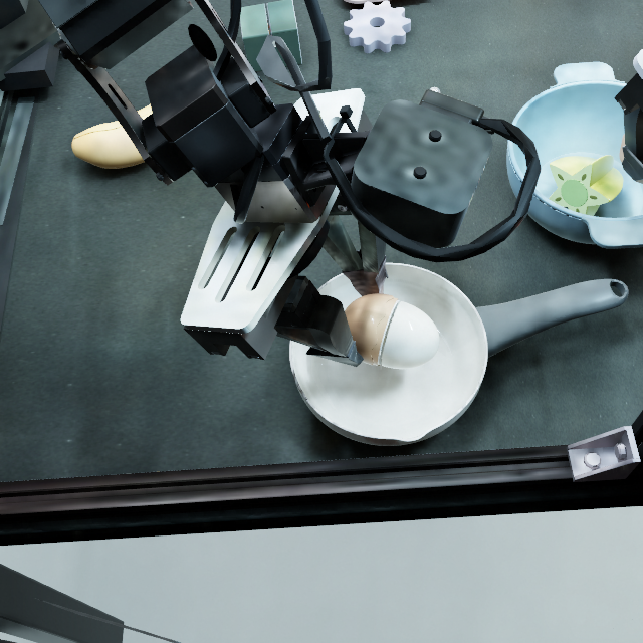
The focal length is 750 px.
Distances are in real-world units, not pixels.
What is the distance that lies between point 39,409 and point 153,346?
8.1 cm

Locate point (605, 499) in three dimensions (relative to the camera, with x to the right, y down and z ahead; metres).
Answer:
(0.162, 0.102, 0.428)

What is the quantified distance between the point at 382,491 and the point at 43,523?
0.658 ft

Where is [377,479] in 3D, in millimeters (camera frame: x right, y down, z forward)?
(31, 88, 419)

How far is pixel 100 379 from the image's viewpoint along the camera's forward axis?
486mm

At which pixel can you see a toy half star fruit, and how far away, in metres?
(582, 174), 0.484 metres

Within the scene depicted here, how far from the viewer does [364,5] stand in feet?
2.06

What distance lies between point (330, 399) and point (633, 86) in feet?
0.78

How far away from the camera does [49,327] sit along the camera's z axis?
0.51 metres

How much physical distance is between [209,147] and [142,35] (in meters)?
0.05

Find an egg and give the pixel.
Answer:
[401,351]

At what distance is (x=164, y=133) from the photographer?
292mm

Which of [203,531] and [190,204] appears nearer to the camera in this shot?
[203,531]

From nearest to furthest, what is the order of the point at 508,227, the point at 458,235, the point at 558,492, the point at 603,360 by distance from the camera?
the point at 508,227, the point at 558,492, the point at 603,360, the point at 458,235

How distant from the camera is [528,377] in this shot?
1.517 feet

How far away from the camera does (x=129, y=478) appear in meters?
0.43

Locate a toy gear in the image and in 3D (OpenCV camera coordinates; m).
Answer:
[380, 13], at (0.049, -0.255, 0.623)

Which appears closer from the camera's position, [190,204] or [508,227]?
[508,227]

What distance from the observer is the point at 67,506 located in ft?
1.40

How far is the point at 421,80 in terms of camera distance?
1.948 ft
